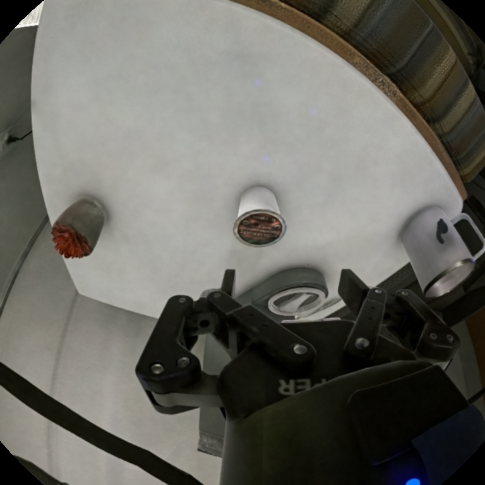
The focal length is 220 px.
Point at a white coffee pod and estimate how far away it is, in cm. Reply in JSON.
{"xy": [250, 228], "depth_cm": 19.6}
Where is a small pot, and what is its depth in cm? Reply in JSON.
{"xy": [81, 220], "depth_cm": 19.1}
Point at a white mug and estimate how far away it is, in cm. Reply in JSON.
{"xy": [429, 250], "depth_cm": 19.8}
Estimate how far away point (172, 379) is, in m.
0.060
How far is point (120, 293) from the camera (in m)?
0.410
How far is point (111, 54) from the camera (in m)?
0.105
